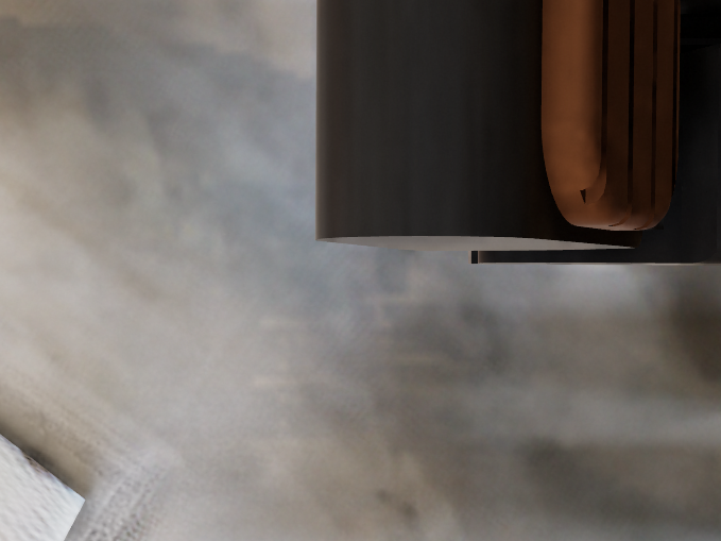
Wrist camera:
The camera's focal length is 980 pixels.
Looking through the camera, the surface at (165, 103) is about 20 centimeters away.
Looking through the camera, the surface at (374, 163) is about 4 centimeters away.
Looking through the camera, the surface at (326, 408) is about 21 centimeters away.
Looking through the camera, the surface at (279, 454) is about 21 centimeters away.
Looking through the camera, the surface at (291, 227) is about 21 centimeters away.
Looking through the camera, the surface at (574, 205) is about 5 centimeters away.
